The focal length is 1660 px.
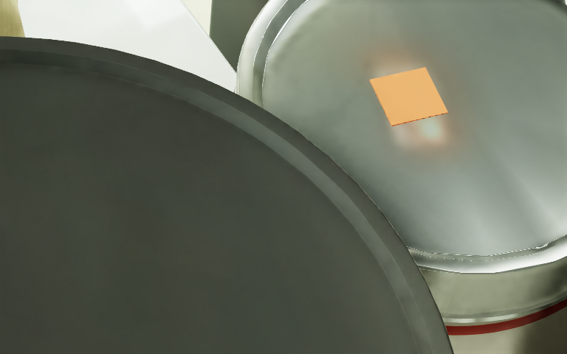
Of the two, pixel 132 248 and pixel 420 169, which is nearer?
pixel 132 248

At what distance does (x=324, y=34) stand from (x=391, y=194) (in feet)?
0.144

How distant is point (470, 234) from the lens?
0.329 m

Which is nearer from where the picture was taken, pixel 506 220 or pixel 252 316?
pixel 252 316

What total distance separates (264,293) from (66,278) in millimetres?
35

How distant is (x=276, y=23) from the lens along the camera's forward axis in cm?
35.7

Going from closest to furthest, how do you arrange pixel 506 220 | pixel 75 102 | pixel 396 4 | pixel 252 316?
1. pixel 252 316
2. pixel 75 102
3. pixel 506 220
4. pixel 396 4

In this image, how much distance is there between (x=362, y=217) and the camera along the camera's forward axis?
0.299m

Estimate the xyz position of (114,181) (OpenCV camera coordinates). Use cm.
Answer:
(-3.1, 0.1, 30.1)

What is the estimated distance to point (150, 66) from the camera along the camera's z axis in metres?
0.315

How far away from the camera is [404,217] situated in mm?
331

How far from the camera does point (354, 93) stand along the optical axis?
0.348 metres

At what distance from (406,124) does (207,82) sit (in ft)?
0.166

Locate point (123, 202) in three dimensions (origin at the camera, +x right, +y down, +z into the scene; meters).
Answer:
(-0.029, 0.005, 0.298)

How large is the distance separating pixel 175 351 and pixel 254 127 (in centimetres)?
5.0

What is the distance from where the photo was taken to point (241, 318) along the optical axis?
0.286m

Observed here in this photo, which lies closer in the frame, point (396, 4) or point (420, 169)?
point (420, 169)

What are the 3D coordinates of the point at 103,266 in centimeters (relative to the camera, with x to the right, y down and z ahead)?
(-3.1, 1.6, 29.0)

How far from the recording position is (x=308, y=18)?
360mm

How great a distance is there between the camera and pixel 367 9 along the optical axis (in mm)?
363

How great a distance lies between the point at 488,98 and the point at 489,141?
0.012 m

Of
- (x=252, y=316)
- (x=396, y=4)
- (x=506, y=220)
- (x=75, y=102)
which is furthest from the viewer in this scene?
(x=396, y=4)

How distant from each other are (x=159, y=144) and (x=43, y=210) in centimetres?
2.6
